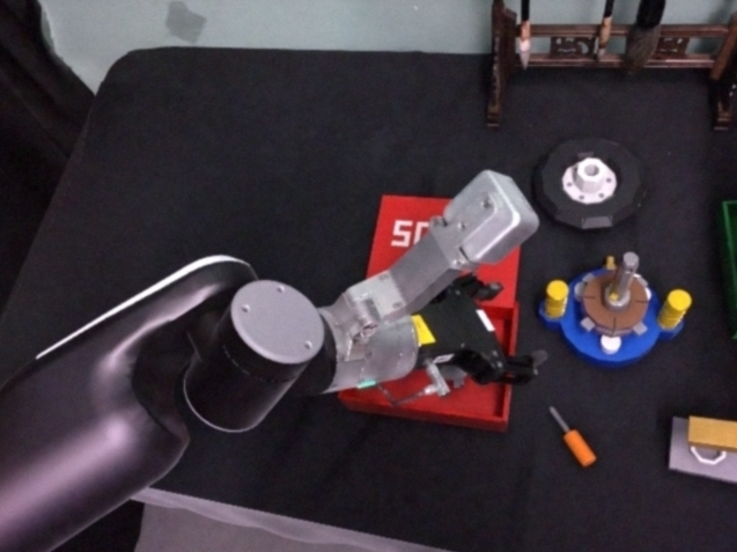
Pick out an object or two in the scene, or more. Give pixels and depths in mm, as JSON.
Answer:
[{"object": "flat rotor", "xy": [587, 325], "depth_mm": 638}, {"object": "wheel", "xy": [595, 171], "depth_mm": 728}, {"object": "black brush", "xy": [525, 1], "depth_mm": 676}, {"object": "spring", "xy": [682, 300], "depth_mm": 611}, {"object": "brown disc", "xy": [598, 282], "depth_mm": 645}, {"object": "large thick brush", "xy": [634, 53], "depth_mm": 709}]

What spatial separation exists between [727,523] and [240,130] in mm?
709

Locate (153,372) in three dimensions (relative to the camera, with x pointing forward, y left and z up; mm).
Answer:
(401, 130, -58)

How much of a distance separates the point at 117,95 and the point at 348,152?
1.224 feet

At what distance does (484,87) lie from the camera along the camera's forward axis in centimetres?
84.5

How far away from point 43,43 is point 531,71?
2.354ft

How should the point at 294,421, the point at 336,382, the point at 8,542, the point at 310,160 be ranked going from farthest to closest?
the point at 310,160 > the point at 294,421 > the point at 336,382 > the point at 8,542

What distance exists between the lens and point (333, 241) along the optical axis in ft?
2.60

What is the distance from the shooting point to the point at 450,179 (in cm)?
79.7

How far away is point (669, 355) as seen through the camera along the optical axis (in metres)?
0.67

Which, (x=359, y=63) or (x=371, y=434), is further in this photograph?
(x=359, y=63)

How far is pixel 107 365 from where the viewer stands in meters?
0.37

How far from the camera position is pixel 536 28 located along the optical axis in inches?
28.72

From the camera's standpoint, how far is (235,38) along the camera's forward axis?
36.83 inches

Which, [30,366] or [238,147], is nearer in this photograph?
[30,366]

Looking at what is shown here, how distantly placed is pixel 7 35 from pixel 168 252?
0.37 m

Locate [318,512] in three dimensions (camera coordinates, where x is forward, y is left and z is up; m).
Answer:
(0.667, 0.050, -0.236)

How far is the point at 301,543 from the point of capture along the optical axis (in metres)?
1.37
